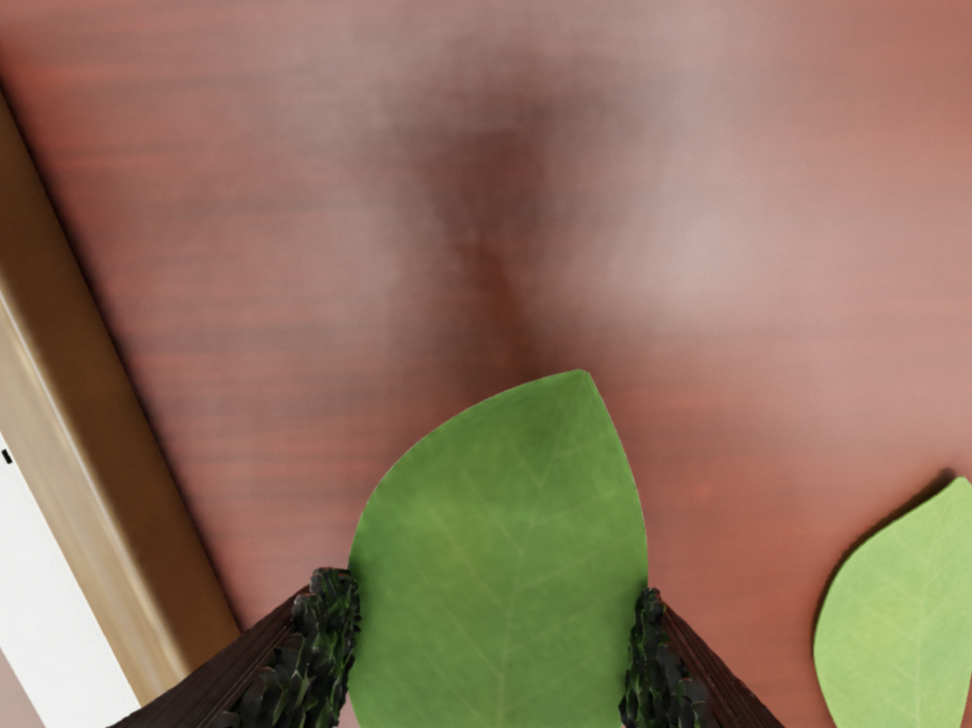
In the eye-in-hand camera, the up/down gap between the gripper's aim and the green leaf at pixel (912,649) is 61 mm down.
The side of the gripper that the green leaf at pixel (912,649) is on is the right.
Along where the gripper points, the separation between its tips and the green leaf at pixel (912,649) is 51 mm.
